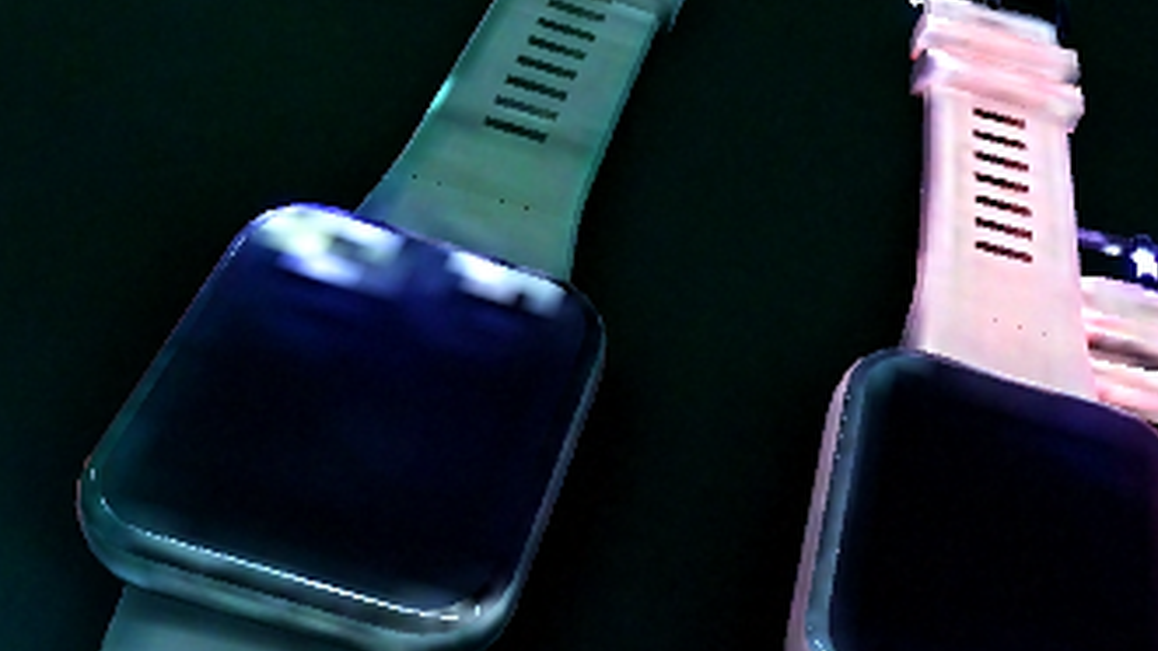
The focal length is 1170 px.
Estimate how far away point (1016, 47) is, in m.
0.171
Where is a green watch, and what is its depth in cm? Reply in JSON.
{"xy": [372, 505], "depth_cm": 10.1}
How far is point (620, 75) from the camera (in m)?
0.152
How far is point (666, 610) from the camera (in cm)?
11.6
